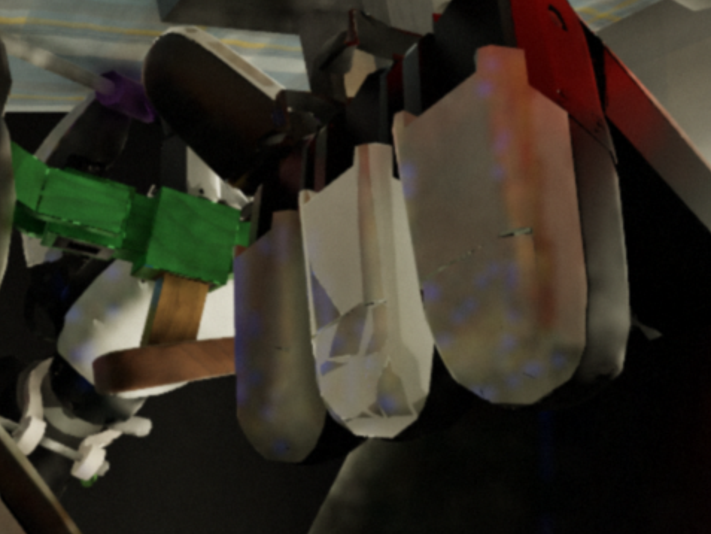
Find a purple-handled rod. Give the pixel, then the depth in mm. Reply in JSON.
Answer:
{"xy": [130, 96], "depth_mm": 345}

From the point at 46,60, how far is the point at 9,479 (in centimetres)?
26.7

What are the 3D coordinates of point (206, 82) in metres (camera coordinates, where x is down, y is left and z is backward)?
(-0.034, 0.027, -0.128)

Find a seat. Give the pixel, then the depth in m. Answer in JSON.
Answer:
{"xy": [172, 364], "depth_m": 0.199}

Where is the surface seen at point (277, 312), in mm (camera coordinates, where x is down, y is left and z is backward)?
(6, 10, -86)

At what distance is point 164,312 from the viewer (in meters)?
0.212

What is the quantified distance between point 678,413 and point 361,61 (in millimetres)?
216

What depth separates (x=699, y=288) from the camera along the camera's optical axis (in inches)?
3.33

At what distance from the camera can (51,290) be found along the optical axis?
336mm

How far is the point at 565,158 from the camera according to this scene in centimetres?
6.0

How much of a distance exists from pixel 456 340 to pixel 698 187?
0.154 feet

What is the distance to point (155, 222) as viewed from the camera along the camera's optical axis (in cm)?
21.2

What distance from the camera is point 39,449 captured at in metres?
0.343

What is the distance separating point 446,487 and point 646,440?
34mm

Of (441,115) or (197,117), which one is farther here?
(197,117)

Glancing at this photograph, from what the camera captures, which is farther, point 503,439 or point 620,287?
point 503,439

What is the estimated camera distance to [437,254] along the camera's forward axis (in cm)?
6.0

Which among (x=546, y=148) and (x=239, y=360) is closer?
(x=546, y=148)

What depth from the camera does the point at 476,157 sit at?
0.193 ft
